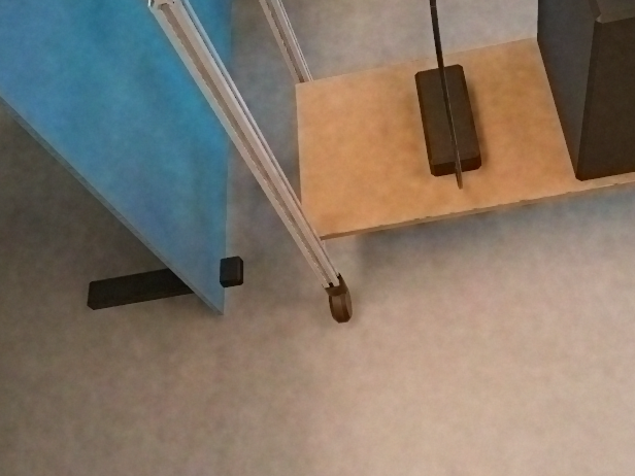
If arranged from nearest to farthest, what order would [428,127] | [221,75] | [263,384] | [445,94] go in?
1. [445,94]
2. [221,75]
3. [428,127]
4. [263,384]

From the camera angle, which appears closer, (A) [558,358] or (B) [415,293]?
(A) [558,358]

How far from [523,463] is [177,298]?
1.723 feet

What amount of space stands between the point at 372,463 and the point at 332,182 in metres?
0.345

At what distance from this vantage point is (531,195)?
0.789m

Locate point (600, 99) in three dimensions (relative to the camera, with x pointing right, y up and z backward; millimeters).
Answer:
(267, 131, -647)

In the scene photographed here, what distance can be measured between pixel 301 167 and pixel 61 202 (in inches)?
19.38

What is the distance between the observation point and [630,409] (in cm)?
82.0

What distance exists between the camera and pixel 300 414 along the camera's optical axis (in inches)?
36.35

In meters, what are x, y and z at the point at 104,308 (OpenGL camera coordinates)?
(-0.307, -0.102, -1.073)

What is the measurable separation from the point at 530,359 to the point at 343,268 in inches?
11.15

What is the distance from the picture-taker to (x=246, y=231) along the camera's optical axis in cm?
107.2

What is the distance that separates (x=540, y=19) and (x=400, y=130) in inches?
8.40

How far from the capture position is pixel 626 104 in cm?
65.6

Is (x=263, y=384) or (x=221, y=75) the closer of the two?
(x=221, y=75)

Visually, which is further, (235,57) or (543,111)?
(235,57)

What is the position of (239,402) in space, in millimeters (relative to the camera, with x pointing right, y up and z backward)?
(-100, -215, -952)

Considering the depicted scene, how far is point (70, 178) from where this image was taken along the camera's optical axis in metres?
1.205

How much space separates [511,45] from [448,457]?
0.521 m

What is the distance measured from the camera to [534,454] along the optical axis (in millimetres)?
826

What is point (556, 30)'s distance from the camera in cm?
73.8

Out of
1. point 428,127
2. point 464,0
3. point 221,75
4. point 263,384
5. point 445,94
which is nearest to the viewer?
point 445,94

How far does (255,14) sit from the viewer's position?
1.278 meters
